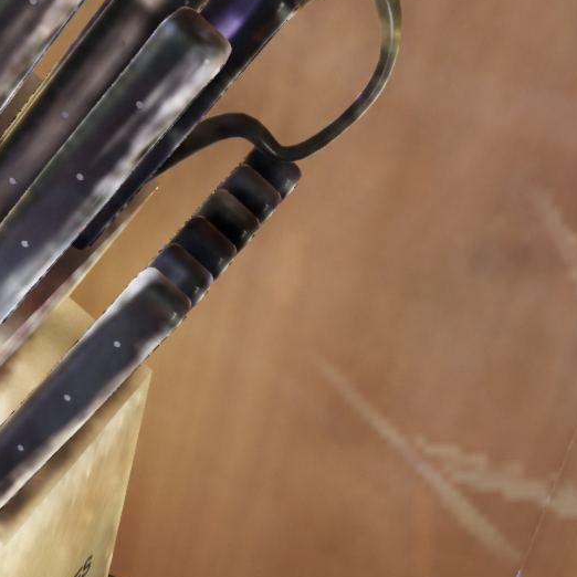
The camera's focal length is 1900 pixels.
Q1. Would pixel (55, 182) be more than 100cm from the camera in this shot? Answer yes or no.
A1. no

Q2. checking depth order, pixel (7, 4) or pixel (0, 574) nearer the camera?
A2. pixel (7, 4)

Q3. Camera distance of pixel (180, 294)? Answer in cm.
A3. 51cm

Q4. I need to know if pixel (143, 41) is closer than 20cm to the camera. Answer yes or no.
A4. no

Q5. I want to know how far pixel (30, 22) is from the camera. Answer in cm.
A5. 47cm

